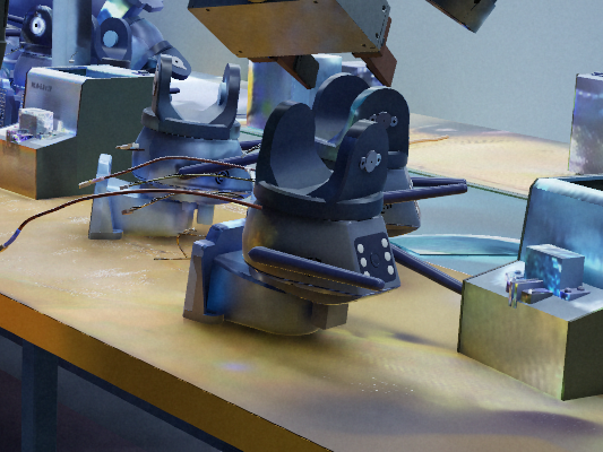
Query: Depth estimate for point (94, 62), please.
A: 758.2 centimeters B: 1469.8 centimeters C: 201.8 centimeters D: 391.1 centimeters
Result: C
Query: what is distance between point (94, 62) and point (453, 345)
A: 102.9 centimeters B: 60.0 centimeters C: 303.3 centimeters D: 176.7 centimeters
Result: A
Query: How much farther into the scene does point (137, 225) lie than point (479, 372)?
A: 6.9 centimeters B: 21.8 centimeters C: 12.3 centimeters D: 38.7 centimeters
Result: D
Query: Point (480, 198) to point (406, 405), how far?
A: 150.3 centimeters B: 83.7 centimeters
Result: B
Query: What's the depth of point (406, 405) in this frame?
A: 99.2 centimeters B: 190.3 centimeters C: 51.8 centimeters
Result: A
Query: What's the straight distance from point (381, 188) over to point (479, 372)?
A: 32.7 centimeters B: 8.7 centimeters C: 16.8 centimeters
Result: C
